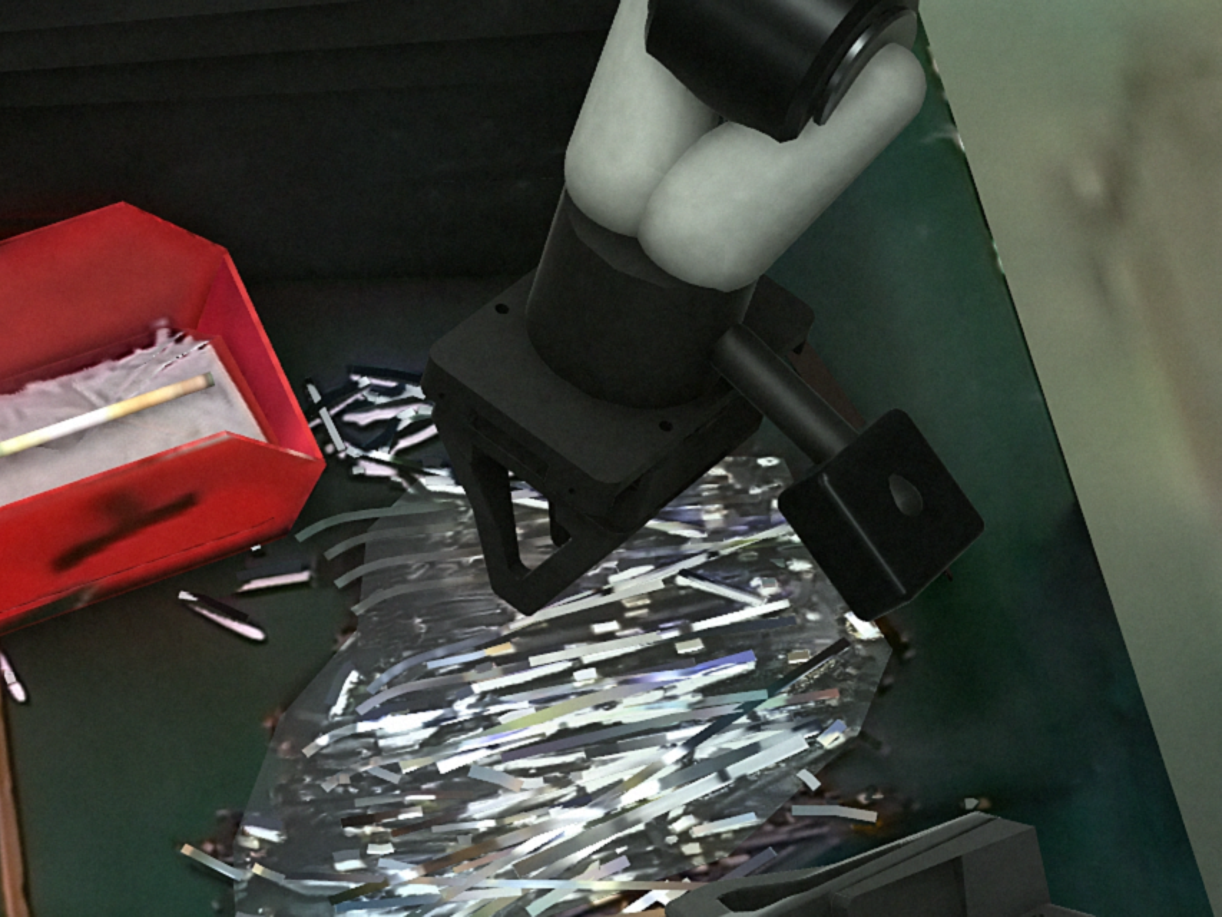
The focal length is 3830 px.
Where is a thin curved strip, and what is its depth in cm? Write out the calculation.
Location: (378, 684)
Edges: (368, 686), (506, 624)
Span in the image = √((506 − 368)² + (686 − 624)²) = 151 px
Real span ≈ 4.8 cm
Depth = focal length × real span ÷ span in the image = 3830 × 4.8 ÷ 151 = 121.7 cm
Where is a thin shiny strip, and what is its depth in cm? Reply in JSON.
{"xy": [426, 715], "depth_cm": 117.8}
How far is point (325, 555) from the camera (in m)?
1.22
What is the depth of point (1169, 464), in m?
2.13
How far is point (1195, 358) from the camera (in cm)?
217.5
